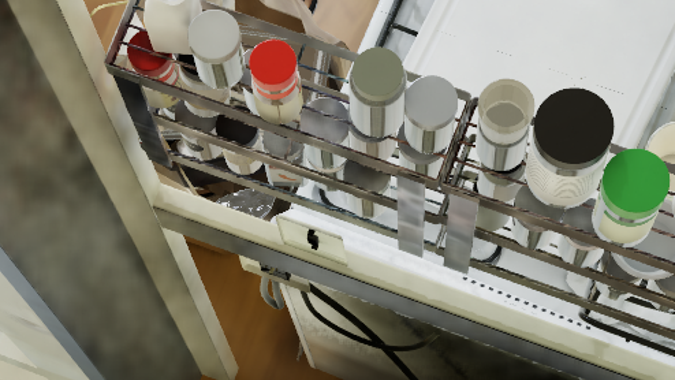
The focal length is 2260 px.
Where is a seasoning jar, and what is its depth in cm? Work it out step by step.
Position in the image: (213, 62)
Edge pixels: (194, 56), (240, 41)
Span in pixels = sqrt((240 - 194)^2 + (56 - 41)^2) = 48 px
Real span: about 4.2 cm
Distance from the camera = focal length * real span / span in pixels = 2260 * 4.2 / 48 = 197.8 cm
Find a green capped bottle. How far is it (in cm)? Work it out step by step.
Position in the image: (631, 194)
Edge pixels: (600, 187), (659, 206)
Span in pixels = sqrt((659 - 600)^2 + (206 - 187)^2) = 62 px
Real span: about 4.9 cm
Distance from the camera = focal length * real span / span in pixels = 2260 * 4.9 / 62 = 178.6 cm
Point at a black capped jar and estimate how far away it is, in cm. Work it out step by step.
Position in the image: (575, 114)
Edge pixels: (530, 138), (606, 157)
Span in pixels = sqrt((606 - 530)^2 + (157 - 138)^2) = 78 px
Real span: about 6.2 cm
Distance from the camera = focal length * real span / span in pixels = 2260 * 6.2 / 78 = 179.6 cm
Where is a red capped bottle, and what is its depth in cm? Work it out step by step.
Position in the image: (278, 79)
Edge pixels: (251, 85), (300, 78)
Span in pixels = sqrt((300 - 251)^2 + (85 - 78)^2) = 49 px
Real span: about 4.1 cm
Distance from the camera = focal length * real span / span in pixels = 2260 * 4.1 / 49 = 189.1 cm
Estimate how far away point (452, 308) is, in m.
2.389
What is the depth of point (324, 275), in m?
2.452
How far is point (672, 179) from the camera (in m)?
2.687
